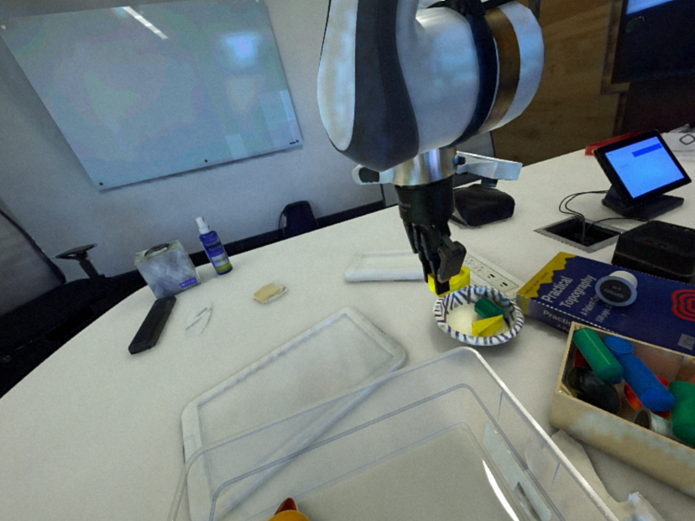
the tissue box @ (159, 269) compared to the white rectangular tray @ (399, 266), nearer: the white rectangular tray
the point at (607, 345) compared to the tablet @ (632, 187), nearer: the point at (607, 345)
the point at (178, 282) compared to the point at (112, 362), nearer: the point at (112, 362)
